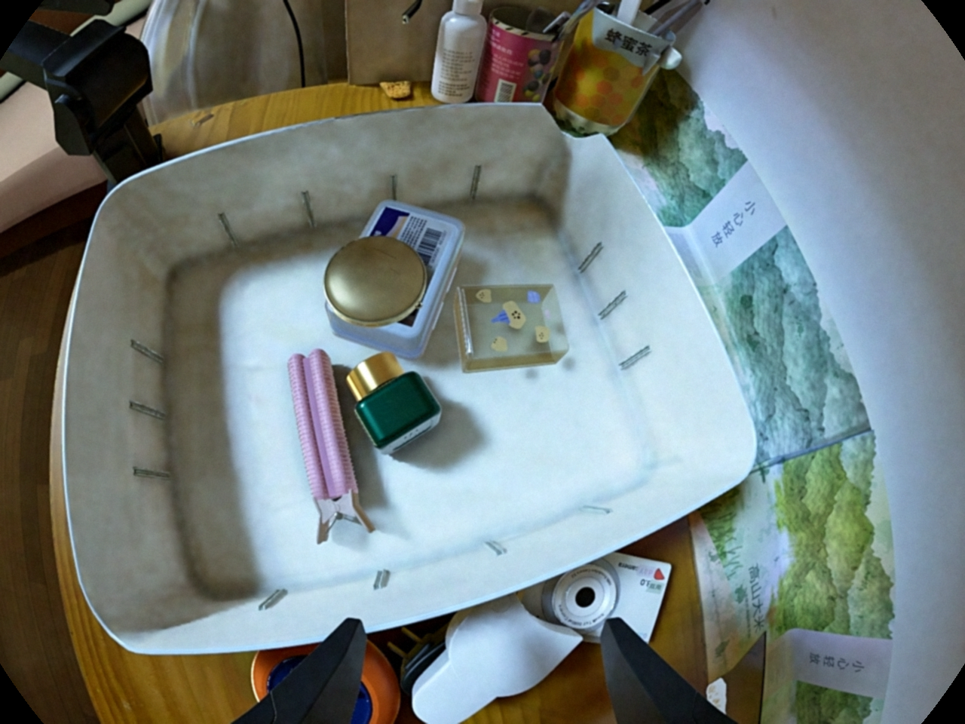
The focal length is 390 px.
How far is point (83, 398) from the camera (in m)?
0.120
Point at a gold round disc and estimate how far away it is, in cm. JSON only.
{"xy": [369, 289], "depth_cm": 19.2}
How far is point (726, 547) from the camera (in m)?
0.227
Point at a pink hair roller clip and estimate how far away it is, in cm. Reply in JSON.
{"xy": [328, 454], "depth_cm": 18.7}
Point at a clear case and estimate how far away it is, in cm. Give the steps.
Pixel: (513, 325)
Endpoints: (456, 330), (563, 319)
Apparent size = sqrt((563 - 456)^2 + (330 - 319)^2) = 108 px
True size: about 6.4 cm
Depth = focal length * true size / apparent size = 390 * 6.4 / 108 = 23.1 cm
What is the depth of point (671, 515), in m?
0.141
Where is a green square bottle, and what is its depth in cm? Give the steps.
Pixel: (394, 402)
Endpoints: (365, 432), (431, 392)
Apparent size = sqrt((431 - 365)^2 + (432 - 392)^2) = 77 px
True size: about 3.8 cm
Depth = focal length * true size / apparent size = 390 * 3.8 / 77 = 19.2 cm
